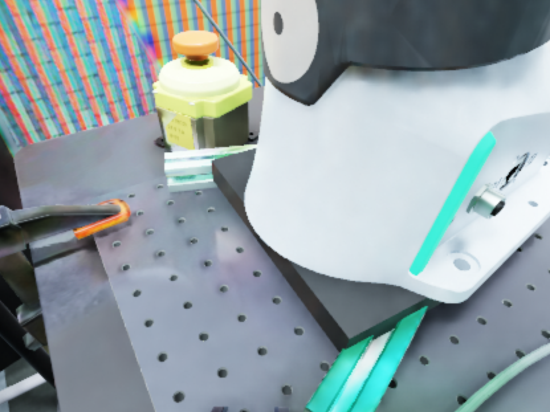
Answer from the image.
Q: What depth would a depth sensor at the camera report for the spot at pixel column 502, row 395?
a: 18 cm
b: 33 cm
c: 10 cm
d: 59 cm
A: a
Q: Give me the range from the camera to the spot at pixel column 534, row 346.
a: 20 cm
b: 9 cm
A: a
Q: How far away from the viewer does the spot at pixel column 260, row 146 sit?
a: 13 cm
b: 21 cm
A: b
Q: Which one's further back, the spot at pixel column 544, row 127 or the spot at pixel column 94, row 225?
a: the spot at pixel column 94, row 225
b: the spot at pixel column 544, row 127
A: a
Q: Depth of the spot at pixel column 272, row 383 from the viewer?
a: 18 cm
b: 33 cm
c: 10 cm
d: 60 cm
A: a
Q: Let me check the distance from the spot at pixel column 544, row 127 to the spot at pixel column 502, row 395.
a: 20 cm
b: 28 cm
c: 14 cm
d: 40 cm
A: c
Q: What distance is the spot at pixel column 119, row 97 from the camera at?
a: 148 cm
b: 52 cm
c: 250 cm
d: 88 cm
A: d
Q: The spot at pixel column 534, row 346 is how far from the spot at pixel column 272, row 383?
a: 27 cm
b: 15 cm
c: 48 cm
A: b
